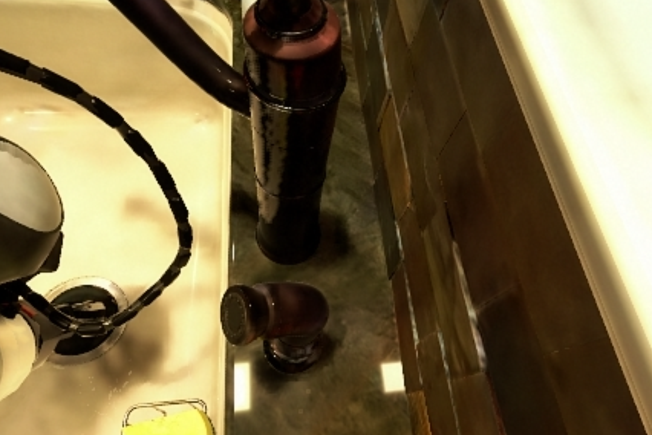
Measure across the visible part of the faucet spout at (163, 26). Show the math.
Physical size ≈ 2.1 cm
Endpoints: (150, 41), (177, 13)
Apparent size = √((177 - 150)² + (41 - 13)²) = 39 px
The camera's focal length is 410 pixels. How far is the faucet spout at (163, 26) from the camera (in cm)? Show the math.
Distance from the camera = focal length × physical size / apparent size = 410 × 2.1 / 39 = 22.1 cm
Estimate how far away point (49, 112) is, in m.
0.63
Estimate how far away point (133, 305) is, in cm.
33.1
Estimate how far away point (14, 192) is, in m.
0.24
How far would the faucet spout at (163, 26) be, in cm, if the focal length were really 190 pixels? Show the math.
Distance from the camera = focal length × physical size / apparent size = 190 × 2.1 / 39 = 10.2 cm
